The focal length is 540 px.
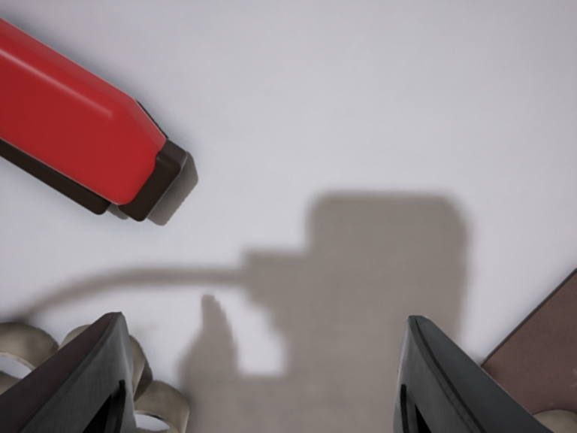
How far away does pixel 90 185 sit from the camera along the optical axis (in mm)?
129

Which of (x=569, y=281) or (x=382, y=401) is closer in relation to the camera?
(x=569, y=281)

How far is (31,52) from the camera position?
11.7 centimetres

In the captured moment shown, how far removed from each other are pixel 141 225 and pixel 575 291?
128mm

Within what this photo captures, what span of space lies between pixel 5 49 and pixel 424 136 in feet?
0.326

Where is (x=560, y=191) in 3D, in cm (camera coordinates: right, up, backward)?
(7.4, 0.7, -14.5)

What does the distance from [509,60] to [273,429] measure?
5.61 inches

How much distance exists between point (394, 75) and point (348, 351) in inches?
3.52

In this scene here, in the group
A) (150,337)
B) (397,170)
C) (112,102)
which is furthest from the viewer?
(150,337)

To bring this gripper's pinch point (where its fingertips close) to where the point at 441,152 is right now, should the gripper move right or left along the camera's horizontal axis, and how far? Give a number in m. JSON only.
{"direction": "right", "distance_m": 0.045}

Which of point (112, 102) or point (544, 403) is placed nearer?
point (112, 102)

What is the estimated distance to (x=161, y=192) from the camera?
0.131 meters

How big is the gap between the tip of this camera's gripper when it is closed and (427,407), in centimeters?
3.3

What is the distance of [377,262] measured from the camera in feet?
0.515

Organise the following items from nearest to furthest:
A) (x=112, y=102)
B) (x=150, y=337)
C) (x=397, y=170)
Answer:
(x=112, y=102)
(x=397, y=170)
(x=150, y=337)

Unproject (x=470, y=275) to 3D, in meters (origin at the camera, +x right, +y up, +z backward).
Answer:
(0.054, -0.017, -0.159)

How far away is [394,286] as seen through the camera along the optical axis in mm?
161

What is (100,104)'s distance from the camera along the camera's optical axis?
12.0 cm

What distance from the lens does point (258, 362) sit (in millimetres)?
176

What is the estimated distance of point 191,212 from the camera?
15.0cm

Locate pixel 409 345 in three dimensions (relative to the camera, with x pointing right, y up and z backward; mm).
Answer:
(21, -22, -92)

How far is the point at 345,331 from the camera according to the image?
170 millimetres

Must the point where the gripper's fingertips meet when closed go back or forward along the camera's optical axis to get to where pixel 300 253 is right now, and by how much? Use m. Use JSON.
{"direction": "forward", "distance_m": 0.056}

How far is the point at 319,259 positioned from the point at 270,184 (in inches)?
1.10

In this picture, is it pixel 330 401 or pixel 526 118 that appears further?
pixel 330 401

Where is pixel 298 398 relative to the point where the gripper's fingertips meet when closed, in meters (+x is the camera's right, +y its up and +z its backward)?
(0.008, -0.039, -0.084)

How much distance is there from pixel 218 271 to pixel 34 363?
2.44 inches
